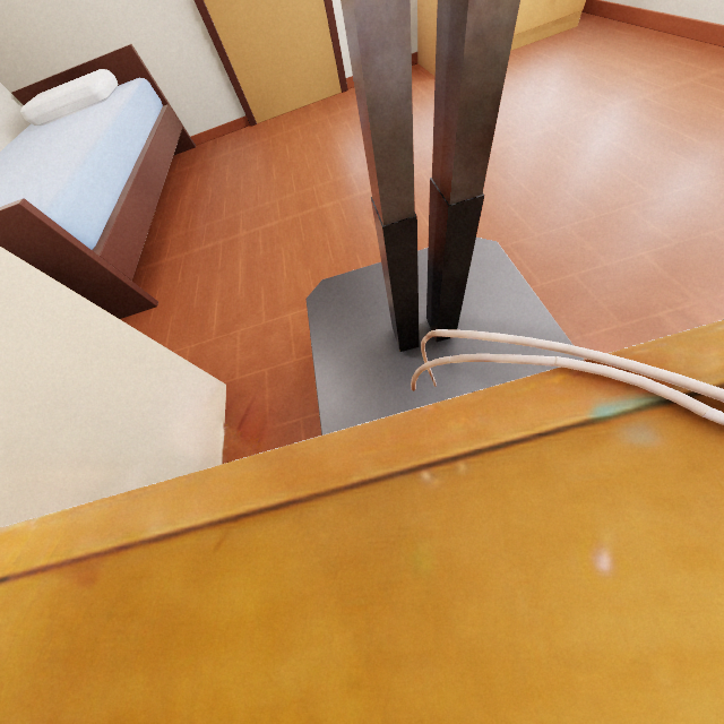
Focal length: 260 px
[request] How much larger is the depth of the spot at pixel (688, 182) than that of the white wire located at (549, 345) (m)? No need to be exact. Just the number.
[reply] 0.99
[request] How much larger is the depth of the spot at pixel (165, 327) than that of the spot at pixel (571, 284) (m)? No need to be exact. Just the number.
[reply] 0.33
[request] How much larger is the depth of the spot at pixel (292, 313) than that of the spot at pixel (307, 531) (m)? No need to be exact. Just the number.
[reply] 1.09
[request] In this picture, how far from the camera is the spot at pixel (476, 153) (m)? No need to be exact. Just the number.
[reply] 0.31
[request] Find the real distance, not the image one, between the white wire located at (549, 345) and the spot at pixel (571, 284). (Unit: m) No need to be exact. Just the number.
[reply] 1.16
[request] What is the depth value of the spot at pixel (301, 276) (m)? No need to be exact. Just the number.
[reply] 1.26
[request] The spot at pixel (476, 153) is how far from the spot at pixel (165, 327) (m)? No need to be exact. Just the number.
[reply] 1.47
